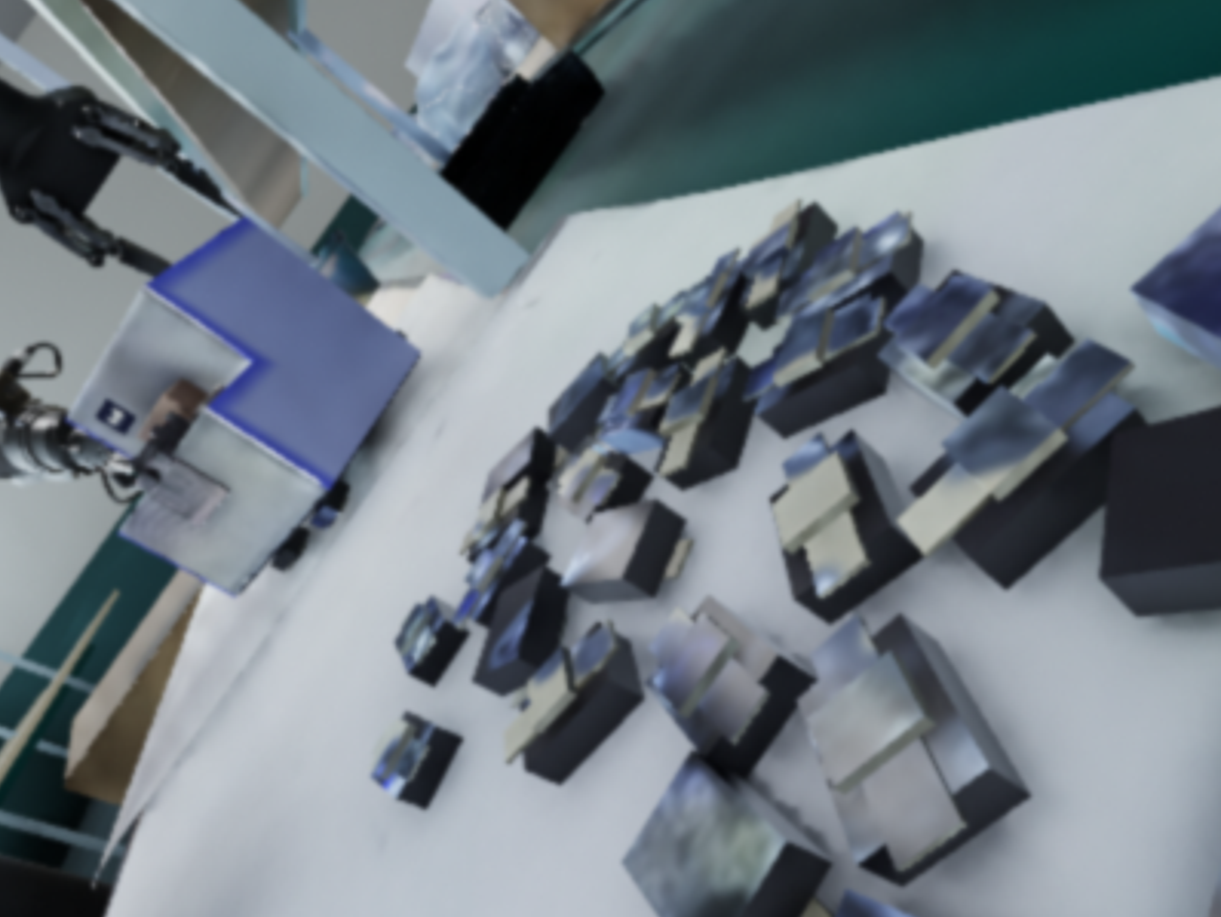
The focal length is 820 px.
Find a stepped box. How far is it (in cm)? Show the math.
Pixel: (207, 366)
Edge pixels: (124, 536), (324, 276)
Size in pixels = sqrt((324 - 124)^2 + (536 - 276)^2) = 328 px
Actual size: about 21.0 cm
Distance = focal length * actual size / size in pixels = 820 * 21.0 / 328 = 52.5 cm
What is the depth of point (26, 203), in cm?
51.5
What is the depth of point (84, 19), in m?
0.87
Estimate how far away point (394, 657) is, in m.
0.28
